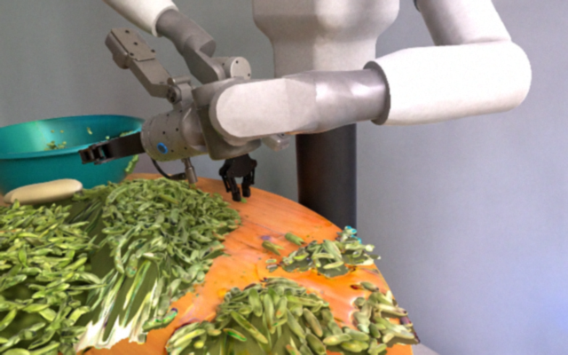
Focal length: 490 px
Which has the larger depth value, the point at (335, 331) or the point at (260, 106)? point at (335, 331)
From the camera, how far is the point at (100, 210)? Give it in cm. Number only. 85.9
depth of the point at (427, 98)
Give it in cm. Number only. 53.8
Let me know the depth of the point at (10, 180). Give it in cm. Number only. 103.4
